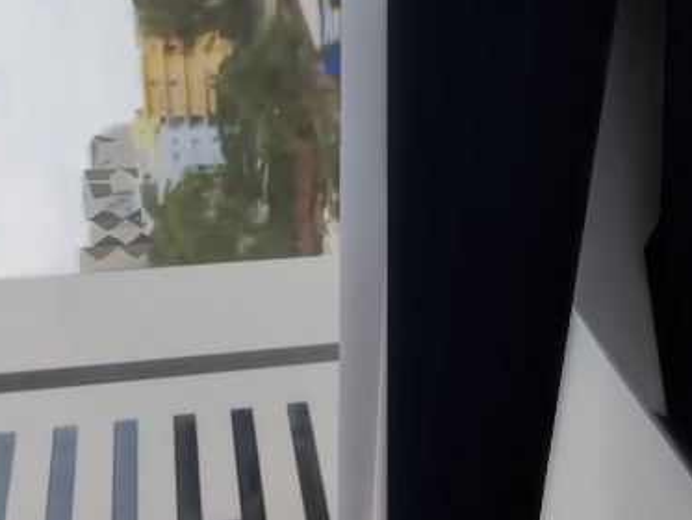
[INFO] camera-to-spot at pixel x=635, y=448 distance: 0.117 metres
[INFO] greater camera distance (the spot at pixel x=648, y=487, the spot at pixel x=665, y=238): the spot at pixel x=648, y=487
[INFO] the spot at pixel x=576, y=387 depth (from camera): 0.134 metres
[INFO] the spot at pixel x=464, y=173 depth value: 0.060 metres
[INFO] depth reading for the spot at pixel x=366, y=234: 0.070 metres
